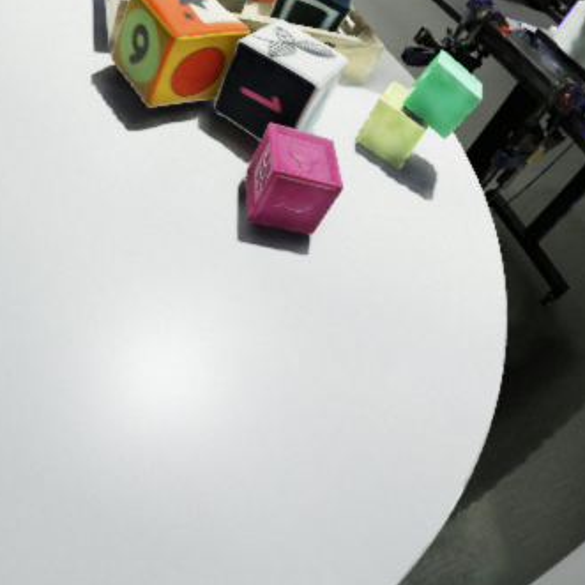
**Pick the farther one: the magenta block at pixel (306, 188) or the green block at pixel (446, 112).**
The green block.

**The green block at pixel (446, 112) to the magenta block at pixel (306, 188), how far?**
0.19 m.

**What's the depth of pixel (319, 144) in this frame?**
0.38 m.

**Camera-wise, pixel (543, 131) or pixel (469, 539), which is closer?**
Pixel (543, 131).

